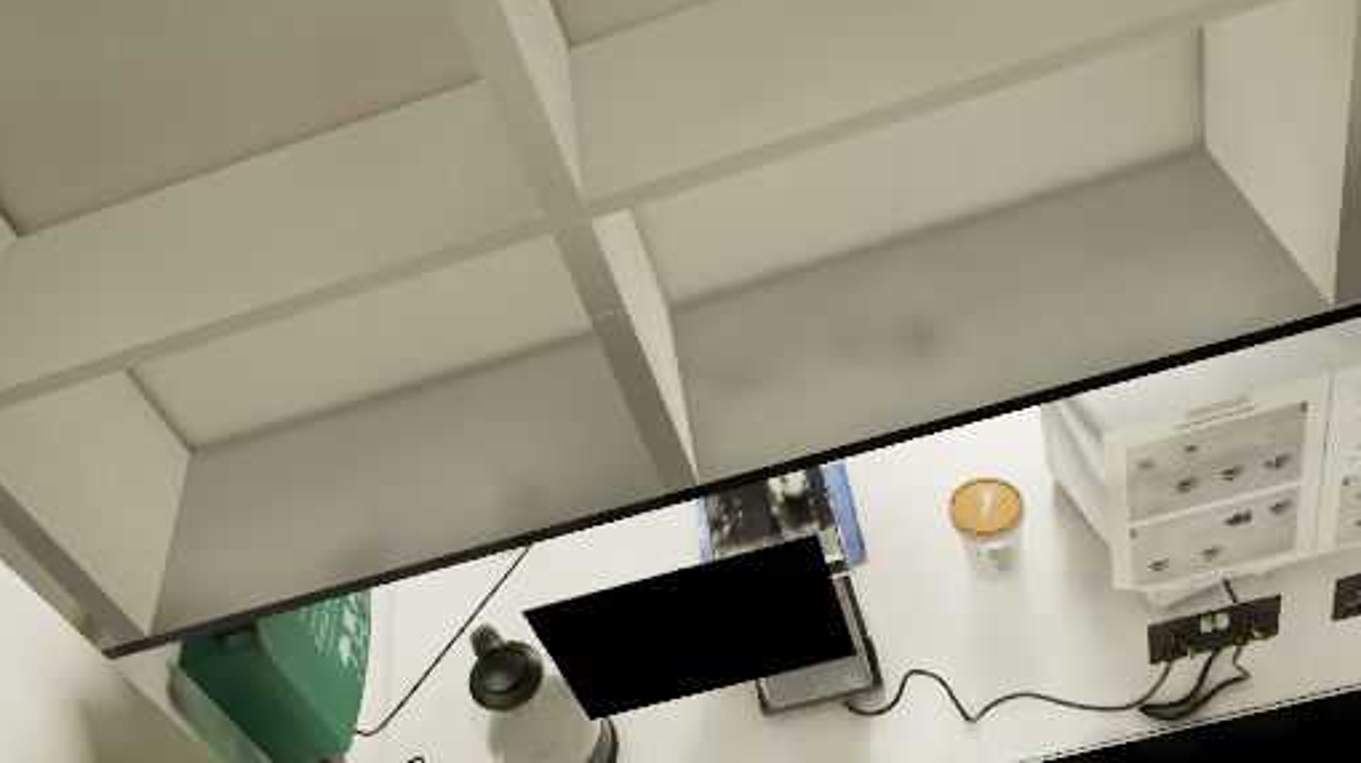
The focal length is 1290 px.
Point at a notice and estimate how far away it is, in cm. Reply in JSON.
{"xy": [1244, 497], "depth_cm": 130.5}
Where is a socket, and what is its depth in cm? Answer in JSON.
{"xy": [1162, 638], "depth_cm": 147.2}
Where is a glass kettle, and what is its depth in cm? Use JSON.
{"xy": [561, 745], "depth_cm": 172.3}
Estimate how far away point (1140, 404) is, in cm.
164.9
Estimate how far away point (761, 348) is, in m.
1.323
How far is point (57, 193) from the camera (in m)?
1.269
